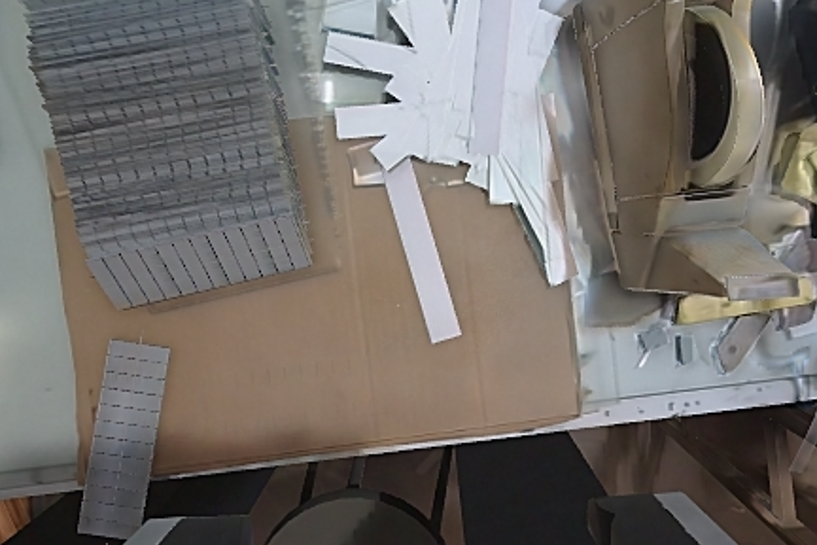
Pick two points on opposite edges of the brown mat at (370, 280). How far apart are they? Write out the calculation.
Physical size ~ 31.7 cm
Edge pixels: (66, 317), (538, 261)
Apparent size = sqrt((538 - 66)**2 + (317 - 261)**2) = 475 px
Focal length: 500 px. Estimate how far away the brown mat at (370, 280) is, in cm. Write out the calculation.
Depth = focal length * physical size / apparent size = 500 * 31.7 / 475 = 33.4 cm
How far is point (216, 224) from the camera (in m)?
0.31
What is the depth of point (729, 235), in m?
0.28
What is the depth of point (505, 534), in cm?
43.1
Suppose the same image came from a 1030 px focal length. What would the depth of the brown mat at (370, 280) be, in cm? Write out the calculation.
Depth = focal length * physical size / apparent size = 1030 * 31.7 / 475 = 68.7 cm
